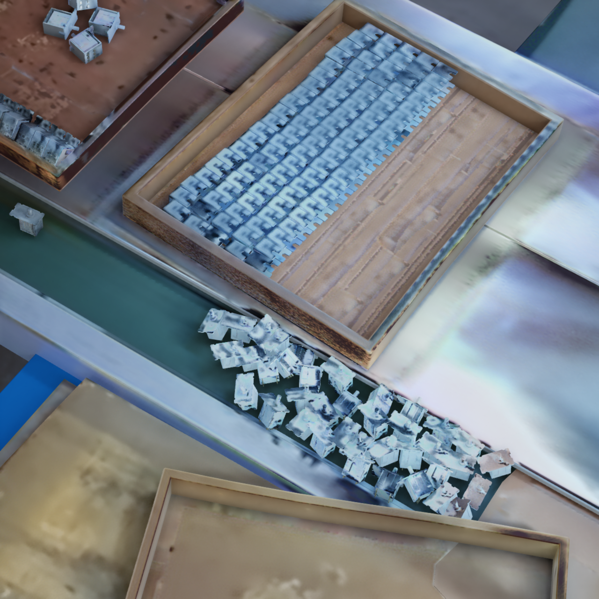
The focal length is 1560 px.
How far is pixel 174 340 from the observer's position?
203.0 cm

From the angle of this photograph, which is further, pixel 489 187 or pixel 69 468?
pixel 489 187

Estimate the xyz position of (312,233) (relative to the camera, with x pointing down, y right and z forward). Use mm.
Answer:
(-89, 17, 2109)

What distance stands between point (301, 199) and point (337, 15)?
0.365 m

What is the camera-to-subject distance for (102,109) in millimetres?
2104

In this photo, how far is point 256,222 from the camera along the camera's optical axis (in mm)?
2074

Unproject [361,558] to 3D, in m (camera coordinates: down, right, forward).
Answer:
(0.307, 0.074, 1.855)

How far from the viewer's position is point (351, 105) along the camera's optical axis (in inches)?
86.90

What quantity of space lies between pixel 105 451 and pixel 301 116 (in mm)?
567

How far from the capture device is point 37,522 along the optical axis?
6.145 feet

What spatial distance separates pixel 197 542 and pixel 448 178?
0.651 meters

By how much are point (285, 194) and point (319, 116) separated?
152mm

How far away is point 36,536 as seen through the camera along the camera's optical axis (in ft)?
6.107

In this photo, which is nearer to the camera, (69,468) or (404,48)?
(69,468)

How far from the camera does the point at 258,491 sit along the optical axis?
72.89 inches

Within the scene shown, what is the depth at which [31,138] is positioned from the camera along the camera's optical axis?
202.6 centimetres

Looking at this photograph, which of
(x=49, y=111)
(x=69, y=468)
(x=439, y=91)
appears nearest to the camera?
(x=69, y=468)
